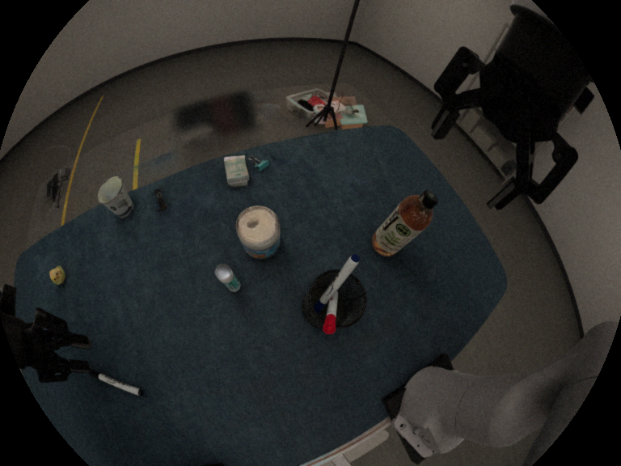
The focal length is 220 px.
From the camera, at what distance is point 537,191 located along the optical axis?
108 millimetres

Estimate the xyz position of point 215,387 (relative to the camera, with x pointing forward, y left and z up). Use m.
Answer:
(0.297, 0.167, -0.271)

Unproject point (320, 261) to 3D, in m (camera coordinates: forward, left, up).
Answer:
(0.441, -0.020, -0.058)

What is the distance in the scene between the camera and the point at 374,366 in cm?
35.9

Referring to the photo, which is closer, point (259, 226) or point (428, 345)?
point (259, 226)

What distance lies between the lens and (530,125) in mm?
94

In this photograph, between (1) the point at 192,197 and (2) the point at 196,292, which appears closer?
(2) the point at 196,292

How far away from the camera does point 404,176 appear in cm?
60.4

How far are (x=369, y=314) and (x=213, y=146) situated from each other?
5.347 ft

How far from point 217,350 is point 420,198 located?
433mm

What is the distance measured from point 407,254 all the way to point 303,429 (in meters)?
0.432

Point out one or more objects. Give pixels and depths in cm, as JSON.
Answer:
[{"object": "white marker", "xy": [137, 391], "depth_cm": 24.3}, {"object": "black mesh pen cup", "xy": [339, 311], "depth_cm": 39.8}, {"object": "amber drink bottle", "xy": [390, 233], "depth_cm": 40.0}, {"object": "white cup", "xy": [120, 203], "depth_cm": 35.9}, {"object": "pale green pack", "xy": [242, 178], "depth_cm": 48.4}]

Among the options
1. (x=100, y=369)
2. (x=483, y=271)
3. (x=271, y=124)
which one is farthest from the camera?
(x=271, y=124)

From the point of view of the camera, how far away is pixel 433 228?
53.4cm

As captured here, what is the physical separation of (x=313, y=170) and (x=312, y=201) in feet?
0.319

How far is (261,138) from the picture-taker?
1621mm

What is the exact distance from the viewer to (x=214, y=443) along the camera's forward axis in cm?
24.1

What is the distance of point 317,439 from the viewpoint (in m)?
0.277
